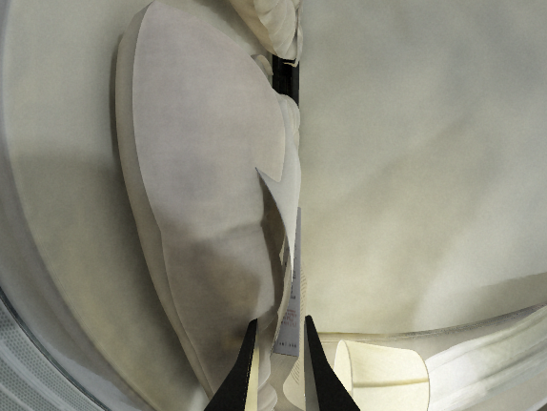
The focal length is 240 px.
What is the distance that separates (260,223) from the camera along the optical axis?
10.4cm

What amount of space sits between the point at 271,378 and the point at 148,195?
160mm

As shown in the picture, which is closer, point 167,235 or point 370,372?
point 167,235

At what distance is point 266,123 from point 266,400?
0.20 m

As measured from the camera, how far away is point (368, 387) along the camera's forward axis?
12.37 inches

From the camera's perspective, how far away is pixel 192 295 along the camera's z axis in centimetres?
8.5

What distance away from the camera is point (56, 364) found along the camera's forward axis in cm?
16.4

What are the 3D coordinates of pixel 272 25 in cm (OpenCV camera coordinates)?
(-0.3, -17.8, 19.3)

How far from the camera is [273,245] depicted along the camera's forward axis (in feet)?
0.37

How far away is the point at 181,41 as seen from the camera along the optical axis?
5.5cm

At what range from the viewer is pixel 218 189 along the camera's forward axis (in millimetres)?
74

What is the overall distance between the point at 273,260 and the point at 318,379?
0.06 metres

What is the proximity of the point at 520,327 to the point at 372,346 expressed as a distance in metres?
0.49

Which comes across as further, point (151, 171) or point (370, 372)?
point (370, 372)

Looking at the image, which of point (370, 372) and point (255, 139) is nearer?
point (255, 139)

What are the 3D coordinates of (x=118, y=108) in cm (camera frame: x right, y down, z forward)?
(-5.1, -3.2, 6.3)

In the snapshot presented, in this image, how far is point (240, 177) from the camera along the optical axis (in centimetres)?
7.9
